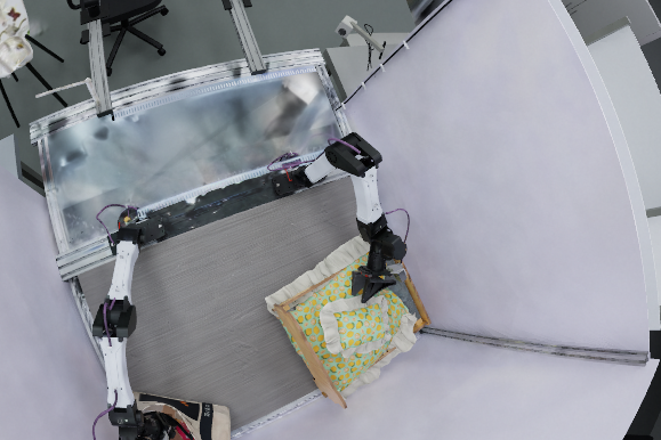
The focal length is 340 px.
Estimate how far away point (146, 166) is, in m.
1.02
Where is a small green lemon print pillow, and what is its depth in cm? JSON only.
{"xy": [343, 316], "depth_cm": 103.6}
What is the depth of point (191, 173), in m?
1.08
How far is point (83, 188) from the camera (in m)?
0.91
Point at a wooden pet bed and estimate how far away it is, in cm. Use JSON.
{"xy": [305, 344], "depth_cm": 93.3}
